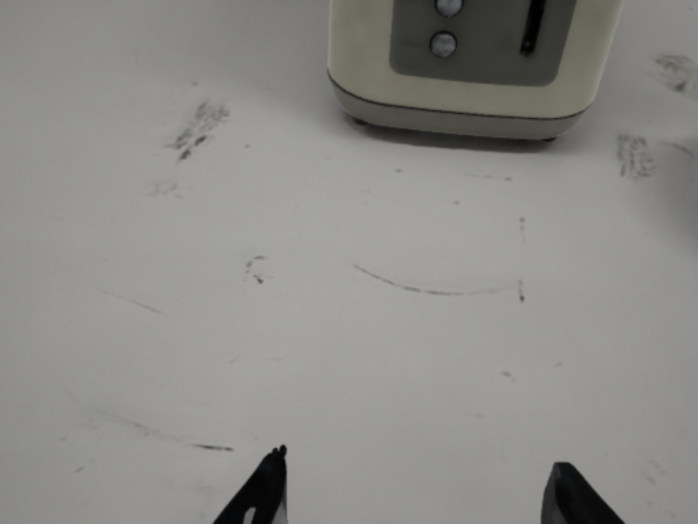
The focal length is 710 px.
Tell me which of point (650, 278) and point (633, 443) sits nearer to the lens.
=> Point (633, 443)
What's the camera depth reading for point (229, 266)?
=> Roughly 314 mm
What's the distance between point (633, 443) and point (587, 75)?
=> Roughly 191 mm
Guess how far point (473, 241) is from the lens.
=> Roughly 333 mm
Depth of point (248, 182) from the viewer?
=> Roughly 359 mm
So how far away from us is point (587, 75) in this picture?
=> Roughly 357 mm
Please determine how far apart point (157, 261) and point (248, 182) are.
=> Roughly 69 mm
